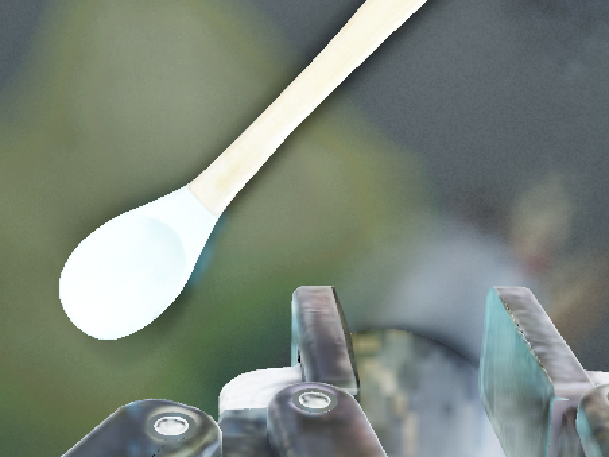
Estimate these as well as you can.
Operator: how far away is the spot at column 504, row 445 from the spot at column 237, row 387
Answer in inches. Roughly is fine.
Robot: 2 inches.
Operator: What is the true 3D distance from the spot at column 22, row 155 to the spot at column 235, row 142 (inches)? Roughly is fine.
Robot: 5 inches.
Operator: Which of the spot at column 338, row 340 and the spot at column 367, row 353 is at the greater distance from the camera?
Robot: The spot at column 367, row 353.
Operator: Depth ordering question: the spot at column 557, row 302 in front of the spot at column 504, row 445 relative to the camera? Answer yes or no.
Robot: No.
